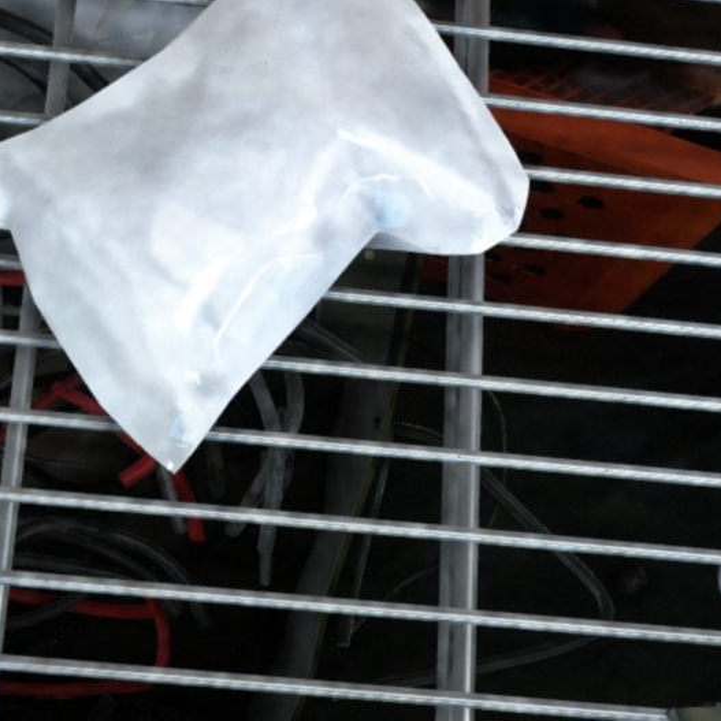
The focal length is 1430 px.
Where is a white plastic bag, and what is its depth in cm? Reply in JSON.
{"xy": [196, 231], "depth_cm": 33.3}
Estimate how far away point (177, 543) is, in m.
0.557
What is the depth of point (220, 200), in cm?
33.3
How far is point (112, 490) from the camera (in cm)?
55.4
